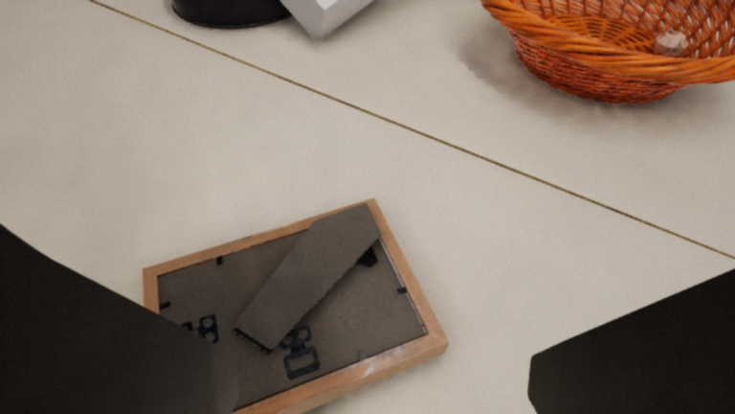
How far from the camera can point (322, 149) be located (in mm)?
376

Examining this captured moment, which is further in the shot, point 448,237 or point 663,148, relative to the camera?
point 663,148

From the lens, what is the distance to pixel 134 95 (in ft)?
1.420

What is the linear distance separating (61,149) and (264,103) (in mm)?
199

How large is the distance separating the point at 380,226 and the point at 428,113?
0.175 meters

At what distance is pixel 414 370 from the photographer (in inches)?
9.83

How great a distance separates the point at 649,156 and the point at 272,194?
350mm

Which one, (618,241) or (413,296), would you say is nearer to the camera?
(413,296)

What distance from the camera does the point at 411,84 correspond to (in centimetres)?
43.9

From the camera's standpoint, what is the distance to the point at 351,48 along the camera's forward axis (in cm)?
48.8

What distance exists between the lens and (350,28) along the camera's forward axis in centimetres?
51.9

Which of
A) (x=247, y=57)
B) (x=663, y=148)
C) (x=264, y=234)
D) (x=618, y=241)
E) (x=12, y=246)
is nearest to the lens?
(x=12, y=246)

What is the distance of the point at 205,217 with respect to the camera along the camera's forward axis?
0.327 m

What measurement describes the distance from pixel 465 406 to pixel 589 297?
12.2 cm

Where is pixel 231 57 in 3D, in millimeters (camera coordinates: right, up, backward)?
(-168, 184, -482)

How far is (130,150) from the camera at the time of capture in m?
0.378

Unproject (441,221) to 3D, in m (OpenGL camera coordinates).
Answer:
(0.061, -0.012, -0.322)
